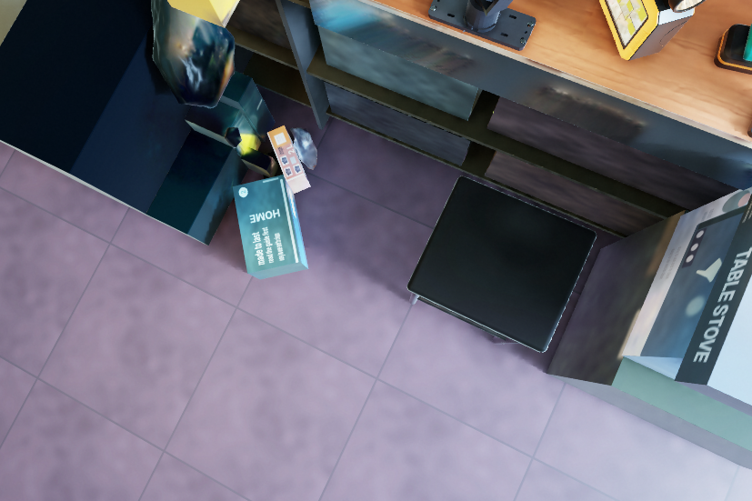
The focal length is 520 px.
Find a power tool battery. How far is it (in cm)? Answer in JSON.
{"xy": [726, 58], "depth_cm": 92.5}
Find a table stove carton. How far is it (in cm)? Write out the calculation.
Position in the image: (686, 287)
Edge pixels: (647, 367), (720, 198)
Size in the image = √((720 − 647)² + (367 − 198)²) = 184 px
Physical size ≈ 41.8 cm
Distance from the camera = focal length × physical size / size in the image = 520 × 41.8 / 184 = 118.1 cm
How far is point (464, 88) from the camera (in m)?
1.405
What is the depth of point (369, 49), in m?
1.442
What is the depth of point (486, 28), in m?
0.994
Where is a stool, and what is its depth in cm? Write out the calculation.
Position in the image: (515, 253)
Edge pixels: (430, 236), (569, 298)
Size in the image = √((569 − 430)² + (298 − 236)²) = 152 px
Physical size ≈ 38.6 cm
Distance from the camera = focal length × physical size / size in the image = 520 × 38.6 / 152 = 132.1 cm
